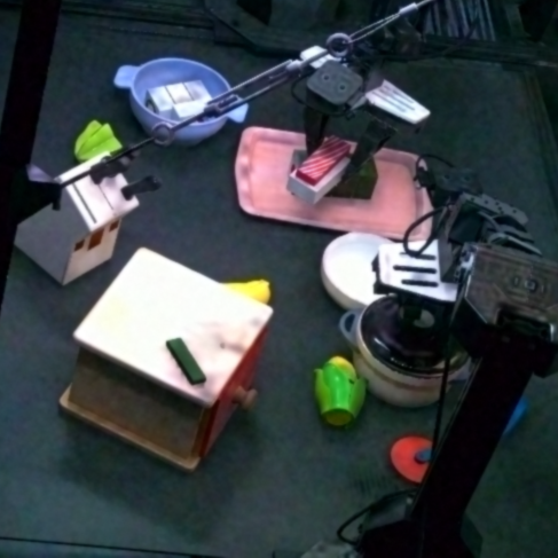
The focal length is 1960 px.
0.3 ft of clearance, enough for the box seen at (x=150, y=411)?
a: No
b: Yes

a

